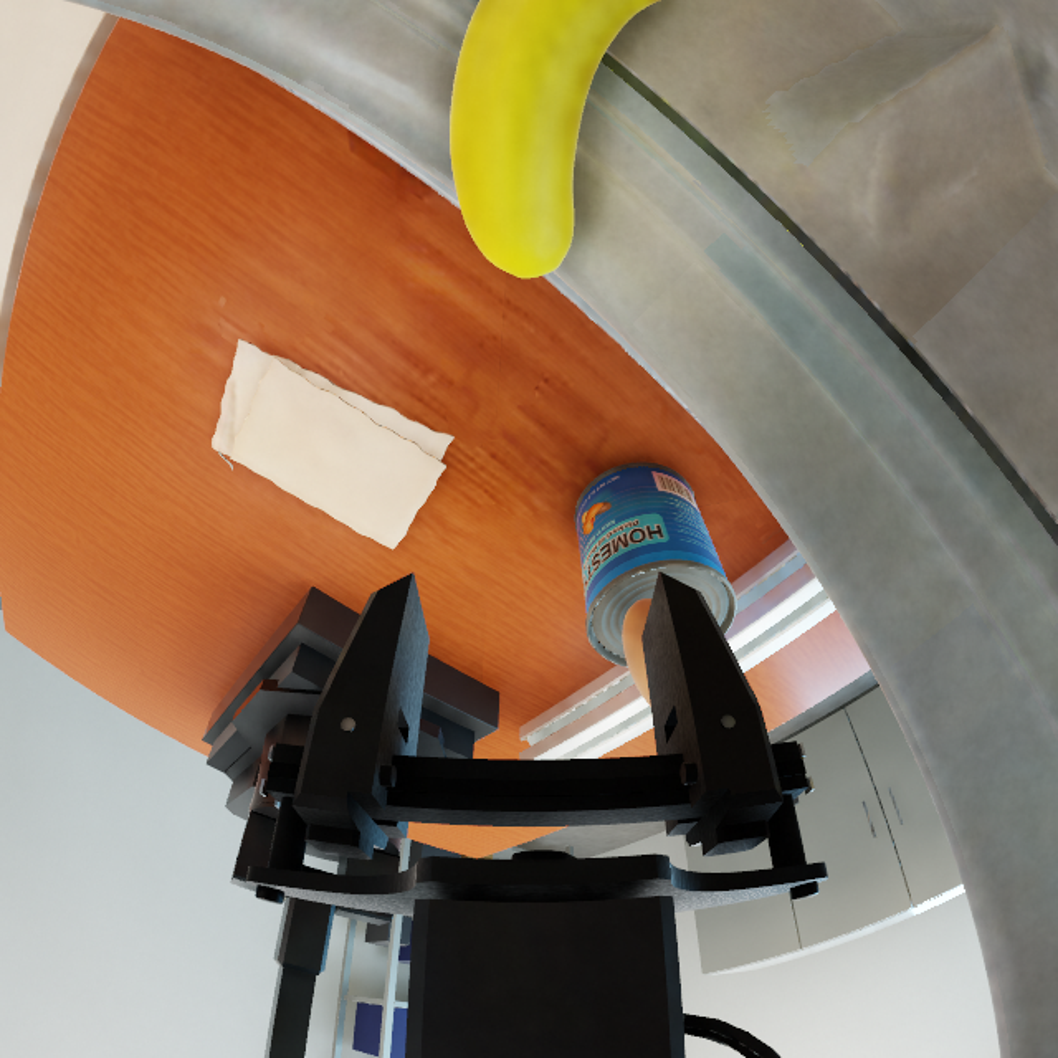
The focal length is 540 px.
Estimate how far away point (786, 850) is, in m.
0.076
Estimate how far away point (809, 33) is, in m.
0.081
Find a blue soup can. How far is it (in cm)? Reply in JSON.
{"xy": [633, 486], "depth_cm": 25.2}
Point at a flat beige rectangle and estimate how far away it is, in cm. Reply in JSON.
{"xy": [301, 420], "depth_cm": 24.7}
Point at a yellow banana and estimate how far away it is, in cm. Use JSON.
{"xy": [518, 167], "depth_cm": 9.6}
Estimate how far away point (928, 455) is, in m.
0.102
